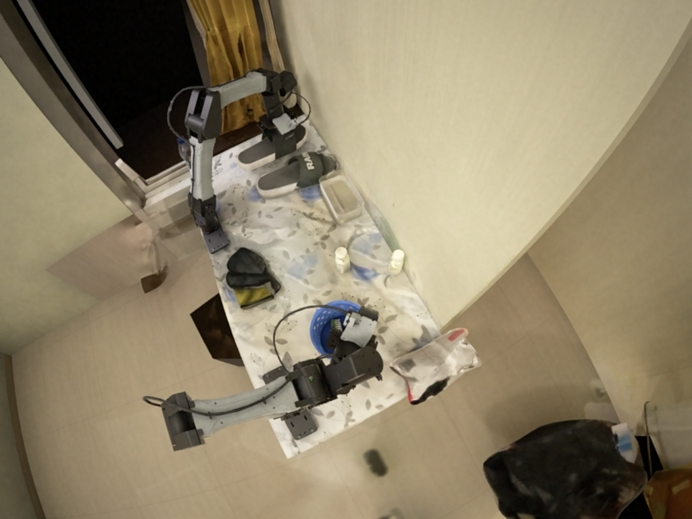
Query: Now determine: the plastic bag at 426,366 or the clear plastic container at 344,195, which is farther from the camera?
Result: The clear plastic container is deeper.
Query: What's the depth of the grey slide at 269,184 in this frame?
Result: Close to 106.5 centimeters.
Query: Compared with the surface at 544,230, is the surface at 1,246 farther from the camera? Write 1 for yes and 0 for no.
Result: 1
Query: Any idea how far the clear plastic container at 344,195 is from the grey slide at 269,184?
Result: approx 25.9 centimeters
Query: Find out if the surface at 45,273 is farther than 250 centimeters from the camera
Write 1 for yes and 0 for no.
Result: 0
